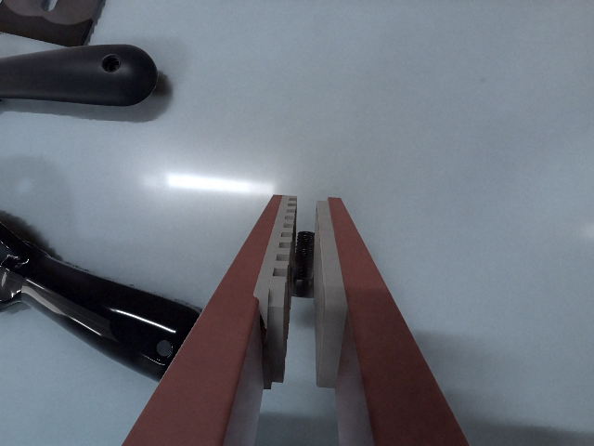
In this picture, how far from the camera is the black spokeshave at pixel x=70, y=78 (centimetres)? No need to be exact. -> 10
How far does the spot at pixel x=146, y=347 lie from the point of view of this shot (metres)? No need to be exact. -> 0.08
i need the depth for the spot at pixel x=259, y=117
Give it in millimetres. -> 108
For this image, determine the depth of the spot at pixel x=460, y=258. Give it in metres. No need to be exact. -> 0.10
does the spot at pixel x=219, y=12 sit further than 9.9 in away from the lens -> no
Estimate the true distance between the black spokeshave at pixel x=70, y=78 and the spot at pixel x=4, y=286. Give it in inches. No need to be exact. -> 3
